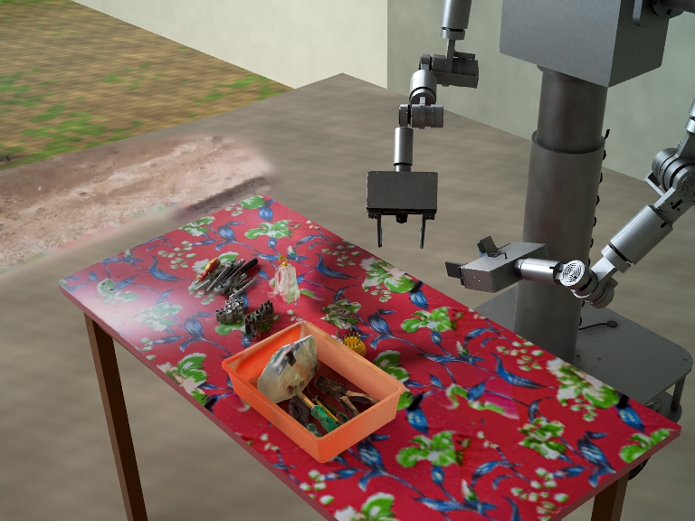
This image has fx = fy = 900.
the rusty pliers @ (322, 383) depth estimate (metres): 1.66
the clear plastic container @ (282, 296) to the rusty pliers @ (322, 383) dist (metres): 0.31
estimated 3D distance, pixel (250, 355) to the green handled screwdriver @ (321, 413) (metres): 0.19
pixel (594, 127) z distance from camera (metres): 1.88
